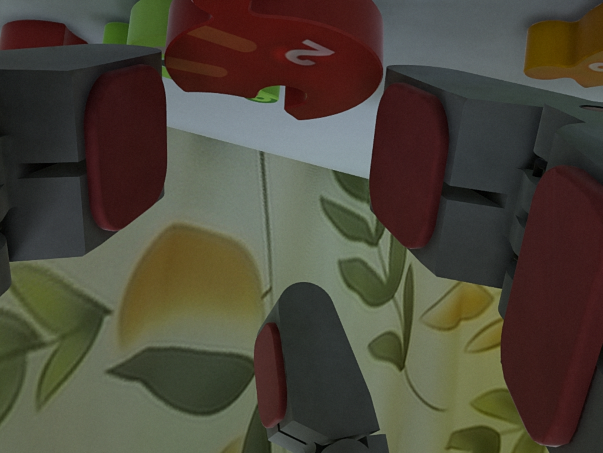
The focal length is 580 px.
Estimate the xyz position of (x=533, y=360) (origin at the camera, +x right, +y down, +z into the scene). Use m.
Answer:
(0.028, 0.016, 0.070)

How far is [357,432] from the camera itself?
0.174 metres

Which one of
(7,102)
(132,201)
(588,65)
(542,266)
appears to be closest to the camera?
(542,266)

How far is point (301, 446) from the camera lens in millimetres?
190

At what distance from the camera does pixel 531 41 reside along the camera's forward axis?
0.156 metres

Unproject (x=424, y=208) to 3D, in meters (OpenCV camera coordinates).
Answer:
(0.023, -0.003, 0.109)

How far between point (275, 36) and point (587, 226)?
0.080m

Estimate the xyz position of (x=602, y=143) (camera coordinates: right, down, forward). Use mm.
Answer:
(34, -10, 67)

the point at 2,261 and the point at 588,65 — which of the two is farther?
the point at 588,65

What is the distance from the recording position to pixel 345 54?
125 millimetres

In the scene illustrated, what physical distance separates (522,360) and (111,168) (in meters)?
0.078

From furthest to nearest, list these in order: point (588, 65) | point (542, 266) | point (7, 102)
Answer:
point (588, 65), point (7, 102), point (542, 266)

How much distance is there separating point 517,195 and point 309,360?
0.324ft

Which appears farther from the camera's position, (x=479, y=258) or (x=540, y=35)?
(x=540, y=35)

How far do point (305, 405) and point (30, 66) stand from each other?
0.120m

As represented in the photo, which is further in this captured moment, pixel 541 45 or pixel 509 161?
pixel 541 45

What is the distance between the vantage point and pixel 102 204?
10.8cm

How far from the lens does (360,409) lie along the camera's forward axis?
17.8 centimetres

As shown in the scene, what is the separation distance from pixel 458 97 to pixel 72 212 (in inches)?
2.83

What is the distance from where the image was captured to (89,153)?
4.10 inches

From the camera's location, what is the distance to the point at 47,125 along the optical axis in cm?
9.9

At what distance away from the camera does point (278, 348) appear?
181 mm

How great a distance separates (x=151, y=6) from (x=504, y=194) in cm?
11.4
